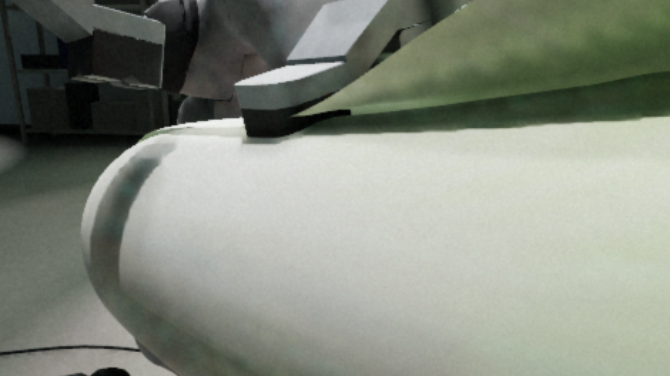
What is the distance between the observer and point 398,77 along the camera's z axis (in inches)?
3.38

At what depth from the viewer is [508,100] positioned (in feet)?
0.276

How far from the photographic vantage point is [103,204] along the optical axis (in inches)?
4.90

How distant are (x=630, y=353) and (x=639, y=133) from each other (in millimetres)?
26

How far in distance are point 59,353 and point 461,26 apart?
1.286m

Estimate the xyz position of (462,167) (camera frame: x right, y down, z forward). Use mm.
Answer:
(16, -2, 69)

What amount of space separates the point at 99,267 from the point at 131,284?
1.9cm

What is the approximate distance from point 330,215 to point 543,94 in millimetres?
37

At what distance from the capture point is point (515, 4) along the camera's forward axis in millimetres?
72

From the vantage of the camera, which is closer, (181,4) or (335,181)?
(335,181)

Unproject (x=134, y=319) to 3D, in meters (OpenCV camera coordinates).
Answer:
(-0.047, 0.031, 0.112)

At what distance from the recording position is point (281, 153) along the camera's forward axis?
0.312 feet

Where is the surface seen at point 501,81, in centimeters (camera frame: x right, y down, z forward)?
(2.6, -1.7, 8.7)

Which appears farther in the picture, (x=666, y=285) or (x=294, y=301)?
(x=294, y=301)

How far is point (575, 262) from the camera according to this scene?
0.053m

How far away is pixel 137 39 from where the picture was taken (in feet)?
0.371

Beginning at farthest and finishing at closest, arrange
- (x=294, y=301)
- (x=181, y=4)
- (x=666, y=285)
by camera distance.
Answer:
(x=181, y=4) → (x=294, y=301) → (x=666, y=285)

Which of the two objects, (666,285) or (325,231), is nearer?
(666,285)

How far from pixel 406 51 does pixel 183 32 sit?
0.520 metres

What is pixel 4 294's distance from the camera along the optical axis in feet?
4.493

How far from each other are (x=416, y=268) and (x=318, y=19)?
0.260ft

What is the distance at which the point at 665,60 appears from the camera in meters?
0.079

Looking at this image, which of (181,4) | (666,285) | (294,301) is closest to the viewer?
(666,285)
